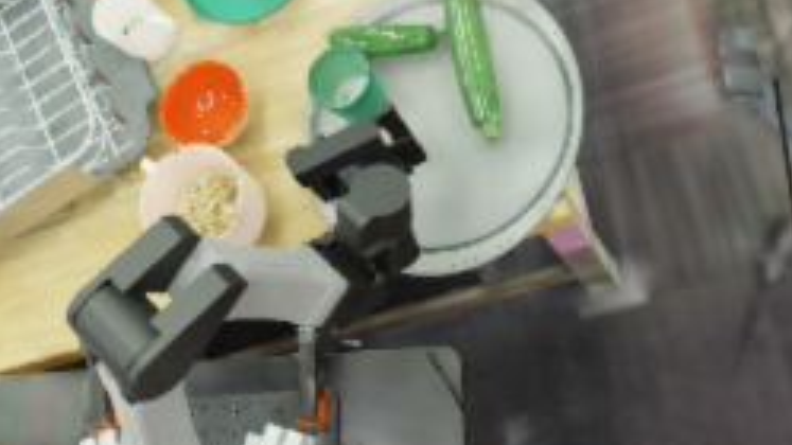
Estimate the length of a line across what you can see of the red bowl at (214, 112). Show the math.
Actual size ≈ 10.0 cm
Edge pixels: (163, 103), (247, 103)
Apparent size = 247 − 163 = 84 px
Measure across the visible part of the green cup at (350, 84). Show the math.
Actual size ≈ 7.3 cm
Edge pixels: (327, 107), (372, 63)
Apparent size = √((372 − 327)² + (107 − 63)²) = 63 px
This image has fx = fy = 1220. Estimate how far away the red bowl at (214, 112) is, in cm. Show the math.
Distance = focal length × actual size / apparent size = 1220 × 10.0 / 84 = 145.2 cm
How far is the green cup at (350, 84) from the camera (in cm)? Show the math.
Distance = focal length × actual size / apparent size = 1220 × 7.3 / 63 = 141.4 cm
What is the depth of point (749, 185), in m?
1.982
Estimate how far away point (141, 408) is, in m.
1.003
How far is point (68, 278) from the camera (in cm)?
149.4
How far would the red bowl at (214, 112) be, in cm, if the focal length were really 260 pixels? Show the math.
Distance = focal length × actual size / apparent size = 260 × 10.0 / 84 = 31.0 cm
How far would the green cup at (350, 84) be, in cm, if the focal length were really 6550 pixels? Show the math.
Distance = focal length × actual size / apparent size = 6550 × 7.3 / 63 = 759.0 cm
